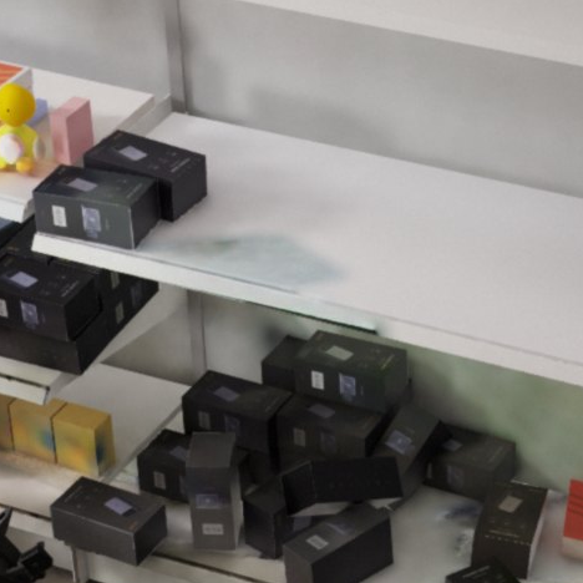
Prompt: Which is the closer of the two, the yellow carton at 31,444 or the black box at 109,218?
Response: the black box

Prompt: Depth to pixel 376,420, please.
Response: about 4.11 m

Prompt: Where along the depth axis is the power bank box at 143,523, counting from the camera?
Response: about 4.01 m

Prompt: Compute the depth of pixel 89,298 in camera coordinates.
Response: about 3.98 m

Prompt: I'd like the distance from the camera to pixel 39,198.
Response: about 3.75 m

